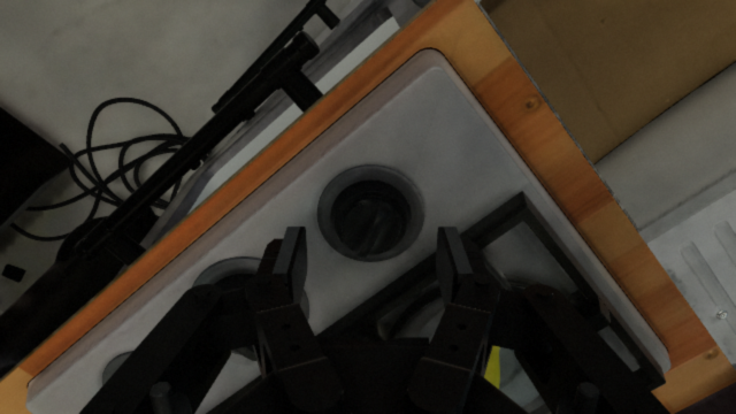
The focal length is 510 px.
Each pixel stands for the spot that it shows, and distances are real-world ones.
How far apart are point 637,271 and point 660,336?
4.8 cm

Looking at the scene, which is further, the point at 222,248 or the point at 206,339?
the point at 222,248

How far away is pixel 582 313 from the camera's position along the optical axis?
0.791 ft

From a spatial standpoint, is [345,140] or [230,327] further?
[345,140]

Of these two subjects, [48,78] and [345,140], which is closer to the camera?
[345,140]

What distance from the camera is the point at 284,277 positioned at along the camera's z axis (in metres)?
0.17

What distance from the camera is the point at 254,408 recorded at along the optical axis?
4.68 inches

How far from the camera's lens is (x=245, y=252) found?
242 millimetres

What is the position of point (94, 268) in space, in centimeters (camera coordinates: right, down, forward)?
(-45.6, 10.3, 84.9)

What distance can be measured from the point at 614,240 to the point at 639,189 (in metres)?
0.06

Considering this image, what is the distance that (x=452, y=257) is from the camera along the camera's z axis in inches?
7.10

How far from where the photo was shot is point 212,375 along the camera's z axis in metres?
0.16

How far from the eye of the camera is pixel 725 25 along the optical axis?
306 mm

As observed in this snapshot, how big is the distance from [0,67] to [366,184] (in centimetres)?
81.0

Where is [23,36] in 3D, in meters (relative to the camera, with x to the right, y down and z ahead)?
(-0.511, -0.253, 0.754)

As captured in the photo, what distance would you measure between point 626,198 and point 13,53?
0.86 metres

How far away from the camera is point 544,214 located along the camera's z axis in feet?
0.77
